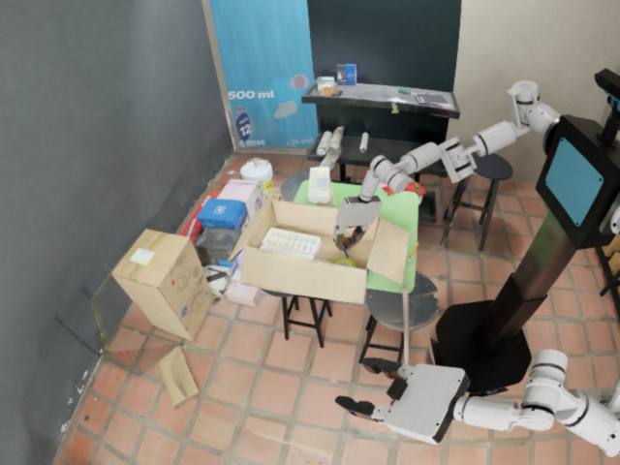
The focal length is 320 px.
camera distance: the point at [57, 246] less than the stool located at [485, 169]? yes
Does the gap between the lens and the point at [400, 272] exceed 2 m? no
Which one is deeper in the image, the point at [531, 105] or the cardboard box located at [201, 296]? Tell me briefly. The cardboard box located at [201, 296].
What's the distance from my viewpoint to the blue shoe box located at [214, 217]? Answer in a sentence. It's roughly 2.14 m from the lens.
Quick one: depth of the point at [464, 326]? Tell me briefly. Around 1.50 m.
